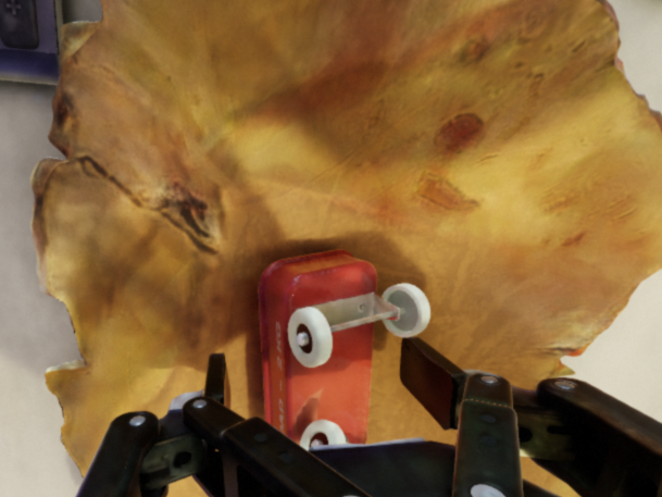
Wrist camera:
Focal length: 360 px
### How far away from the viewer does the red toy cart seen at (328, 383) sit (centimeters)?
14.9 centimeters

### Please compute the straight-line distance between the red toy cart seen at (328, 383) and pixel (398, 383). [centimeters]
5.2 centimeters

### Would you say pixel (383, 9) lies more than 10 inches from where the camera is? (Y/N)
N

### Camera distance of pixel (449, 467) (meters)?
0.085 meters

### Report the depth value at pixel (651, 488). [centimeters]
10.4 centimeters

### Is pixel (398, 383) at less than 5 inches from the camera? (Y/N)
N

